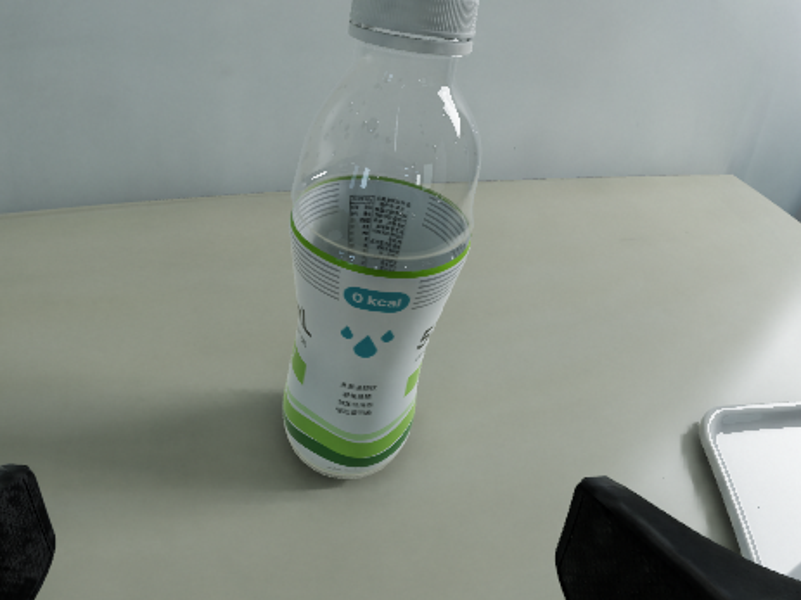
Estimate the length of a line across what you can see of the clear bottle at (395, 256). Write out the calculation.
True span ≈ 6.1 cm
Endpoints: (290, 240), (461, 267)
Apparent span = √((461 − 290)² + (267 − 240)²) = 173 px
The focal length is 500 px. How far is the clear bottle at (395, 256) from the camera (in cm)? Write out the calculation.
Distance from the camera = focal length × true span / apparent span = 500 × 6.1 / 173 = 17.6 cm
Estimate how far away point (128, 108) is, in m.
0.40
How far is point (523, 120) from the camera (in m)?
0.54
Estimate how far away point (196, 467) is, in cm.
23.4
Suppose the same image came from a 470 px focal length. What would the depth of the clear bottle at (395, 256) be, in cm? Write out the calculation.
Distance from the camera = focal length × true span / apparent span = 470 × 6.1 / 173 = 16.6 cm
